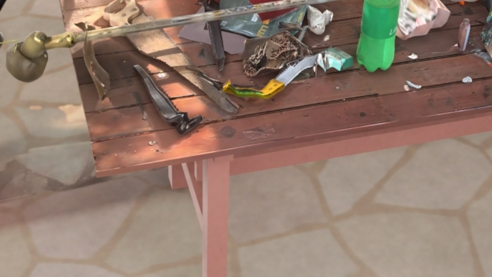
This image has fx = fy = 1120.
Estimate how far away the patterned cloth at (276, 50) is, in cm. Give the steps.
Real size ≈ 17.9 cm
Edge pixels: (242, 59), (305, 44)
Apparent size = √((305 − 242)² + (59 − 44)²) = 65 px
Depth = focal length × real size / apparent size = 1120 × 17.9 / 65 = 308.4 cm
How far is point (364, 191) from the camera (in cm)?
376.5
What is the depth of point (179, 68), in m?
3.009
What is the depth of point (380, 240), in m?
3.599
